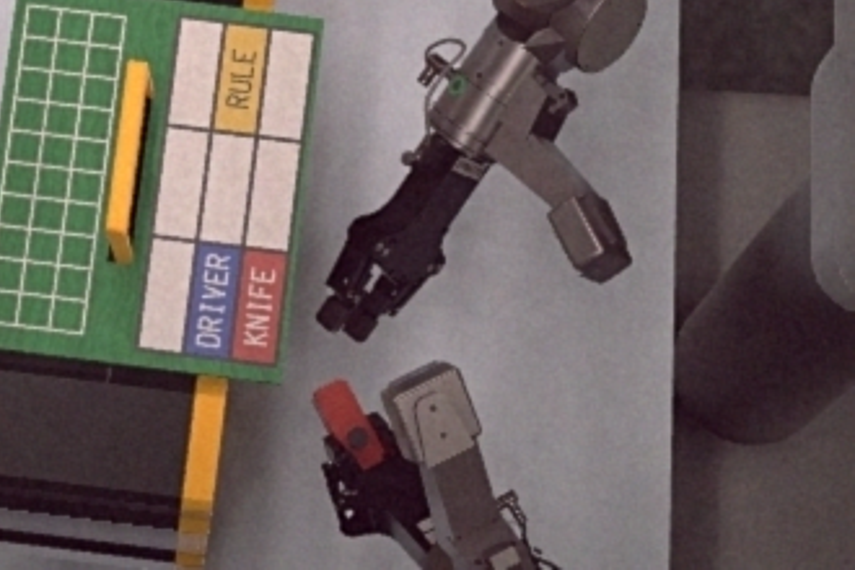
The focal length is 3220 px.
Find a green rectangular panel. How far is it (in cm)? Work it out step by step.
Location: (213, 148)
Opposite edges: (123, 364), (169, 0)
Span in pixels = √((169 - 123)² + (364 - 0)²) = 367 px
Real span ≈ 22.9 cm
Depth = focal length × real span / span in pixels = 3220 × 22.9 / 367 = 200.9 cm
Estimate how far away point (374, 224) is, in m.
2.12
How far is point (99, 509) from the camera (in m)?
1.95
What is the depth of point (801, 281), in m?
2.17
